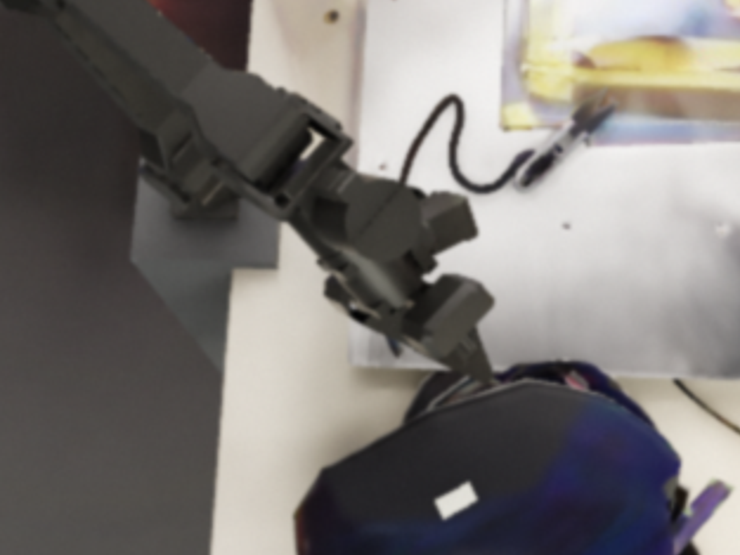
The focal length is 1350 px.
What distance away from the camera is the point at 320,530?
3.660ft

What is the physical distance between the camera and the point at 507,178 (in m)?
1.269

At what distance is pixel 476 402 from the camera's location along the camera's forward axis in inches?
44.75

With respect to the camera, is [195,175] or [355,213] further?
[195,175]

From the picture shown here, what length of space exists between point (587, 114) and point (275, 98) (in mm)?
423

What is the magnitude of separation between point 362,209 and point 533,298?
373mm

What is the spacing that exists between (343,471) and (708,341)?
0.348 meters

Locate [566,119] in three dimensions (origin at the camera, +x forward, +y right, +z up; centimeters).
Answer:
(128.6, 18.4, 14.9)

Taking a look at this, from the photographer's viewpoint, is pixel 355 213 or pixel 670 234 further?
pixel 670 234

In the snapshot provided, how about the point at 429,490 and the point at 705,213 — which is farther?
the point at 705,213

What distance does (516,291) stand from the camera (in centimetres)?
124.2

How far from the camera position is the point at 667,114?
1279 millimetres

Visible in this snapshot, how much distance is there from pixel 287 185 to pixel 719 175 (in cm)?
49.3

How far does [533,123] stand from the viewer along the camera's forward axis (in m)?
1.287

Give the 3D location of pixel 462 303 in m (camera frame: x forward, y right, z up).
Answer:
(0.958, 0.065, -0.018)

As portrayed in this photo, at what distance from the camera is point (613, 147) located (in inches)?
50.22

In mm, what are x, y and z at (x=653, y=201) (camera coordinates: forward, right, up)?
(1258, 259, 69)

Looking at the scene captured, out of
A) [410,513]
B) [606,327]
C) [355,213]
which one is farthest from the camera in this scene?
[606,327]

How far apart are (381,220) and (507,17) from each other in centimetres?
47.8

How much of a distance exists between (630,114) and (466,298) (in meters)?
0.402

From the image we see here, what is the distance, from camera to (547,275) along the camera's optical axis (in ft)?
4.083

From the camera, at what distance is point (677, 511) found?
115.7cm

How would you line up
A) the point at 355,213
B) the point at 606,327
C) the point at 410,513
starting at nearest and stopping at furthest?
1. the point at 355,213
2. the point at 410,513
3. the point at 606,327
